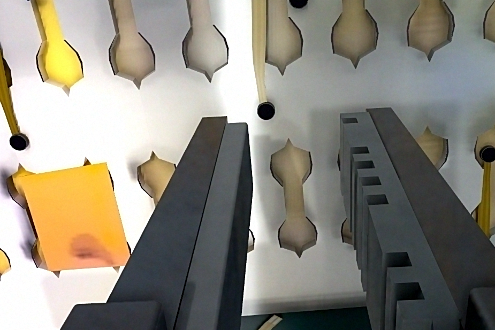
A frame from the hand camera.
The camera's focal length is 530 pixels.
(1) What's the distance from the claw tips to the yellow strip @ [18, 139]?
A: 6.9 cm
B: 2.1 cm
C: 3.8 cm
D: 12.5 cm
Solution: A
(2) Would you say the end effector should go up or down, in its camera view, to point directly at the tan strip @ [268, 325]?
A: down
B: up
Solution: A
(3) Right or left: which way to slide the gripper toward the spot at [95, 190]?
A: right
B: left
Solution: B
(4) tool tip to the spot at [229, 102], distance please
A: 12.5 cm
B: 3.9 cm
C: 2.2 cm
D: 7.0 cm
Solution: B
(5) What lateral offset separates the tan strip @ [268, 325] from the gripper's fingertips?
Solution: left by 0.5 cm
(6) Vertical offset of the spot at [95, 190] w.r.t. gripper axis, gripper frame.
A: down by 2.5 cm
B: up by 2.5 cm
Solution: A
(7) What distance is the spot at [297, 277] from the robot's fingertips?
A: 13.1 cm
B: 6.2 cm
C: 9.0 cm
Solution: B
